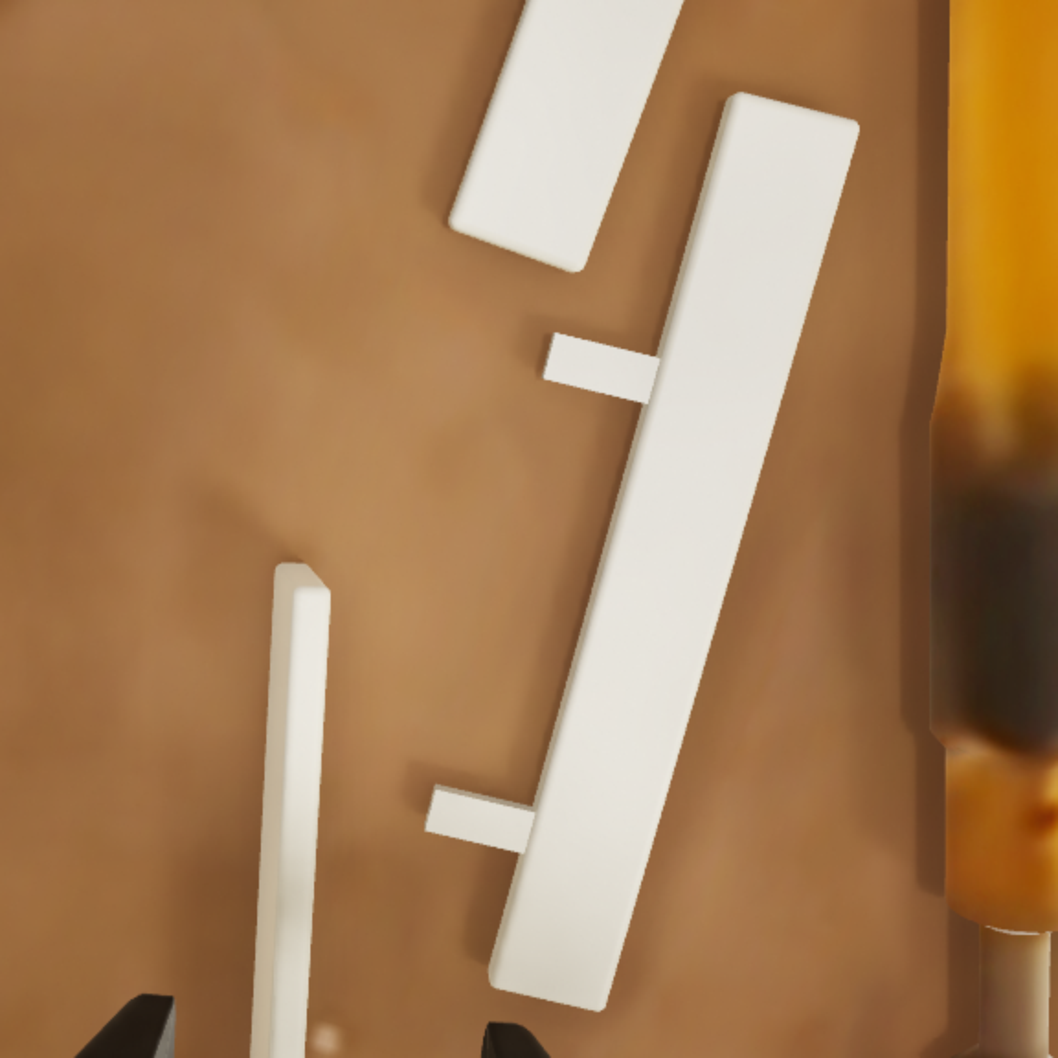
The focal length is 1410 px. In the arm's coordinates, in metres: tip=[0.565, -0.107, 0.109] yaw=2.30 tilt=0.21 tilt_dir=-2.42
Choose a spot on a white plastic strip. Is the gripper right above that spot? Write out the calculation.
White plastic strip: at (300, 728)
Going straight down, the gripper lands at: (333, 906)
Offset right in the picture ≈ -0.005 m
Offset up in the picture ≈ 0.022 m
Picture right, in the arm's axes = (cos(yaw), sin(yaw)) = (cos(2.30), sin(2.30)) = (-0.666, 0.746)
Picture up, in the arm's axes = (-sin(yaw), cos(yaw)) = (-0.746, -0.666)
Move = offset right · picture right + offset up · picture up = -0.005 · (-0.666, 0.746) + 0.022 · (-0.746, -0.666) = (-0.013, -0.018) m
New position = tip + move = (0.565, -0.107) + (-0.013, -0.018) = (0.552, -0.125) m
Length of the move = √((-0.013)² + (-0.018)²) = 0.022 m
Lined up (within 0.02 m)? 0.022 ≥ 0.02, so no
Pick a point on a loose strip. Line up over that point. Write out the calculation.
Loose strip: at (539, 135)
Going straight down, the gripper lands at: (333, 906)
Offset right in the picture ≈ 0.012 m
Offset up in the picture ≈ 0.074 m
Picture right, in the arm's axes = (cos(yaw), sin(yaw)) = (cos(2.30), sin(2.30)) = (-0.666, 0.746)
Picture up, in the arm's axes = (-sin(yaw), cos(yaw)) = (-0.746, -0.666)
Move = offset right · picture right + offset up · picture up = 0.012 · (-0.666, 0.746) + 0.074 · (-0.746, -0.666) = (-0.063, -0.040) m
New position = tip + move = (0.565, -0.107) + (-0.063, -0.040) = (0.502, -0.147) m
Length of the move = √((-0.063)² + (-0.040)²) = 0.075 m
Lined up before moving (within 0.02 m)? 0.075 ≥ 0.02, so no
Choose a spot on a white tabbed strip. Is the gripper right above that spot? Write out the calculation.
White tabbed strip: at (798, 193)
Going straight down, the gripper lands at: (333, 906)
Offset right in the picture ≈ 0.036 m
Offset up in the picture ≈ 0.071 m
Picture right, in the arm's axes = (cos(yaw), sin(yaw)) = (cos(2.30), sin(2.30)) = (-0.666, 0.746)
Picture up, in the arm's axes = (-sin(yaw), cos(yaw)) = (-0.746, -0.666)
Move = offset right · picture right + offset up · picture up = 0.036 · (-0.666, 0.746) + 0.071 · (-0.746, -0.666) = (-0.077, -0.020) m
New position = tip + move = (0.565, -0.107) + (-0.077, -0.020) = (0.488, -0.127) m
Length of the move = √((-0.077)² + (-0.020)²) = 0.080 m
Lined up (within 0.02 m)? 0.080 ≥ 0.02, so no
